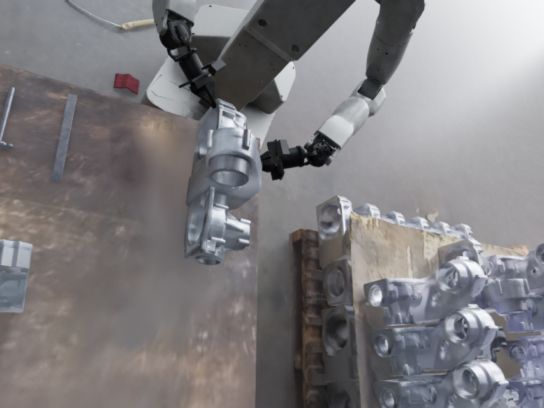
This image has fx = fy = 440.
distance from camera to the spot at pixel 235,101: 167 cm
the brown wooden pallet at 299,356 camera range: 183 cm
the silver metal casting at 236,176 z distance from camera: 114 cm
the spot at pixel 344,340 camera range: 185 cm
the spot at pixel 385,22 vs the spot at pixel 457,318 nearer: The spot at pixel 385,22
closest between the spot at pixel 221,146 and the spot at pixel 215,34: The spot at pixel 221,146
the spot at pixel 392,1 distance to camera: 119 cm
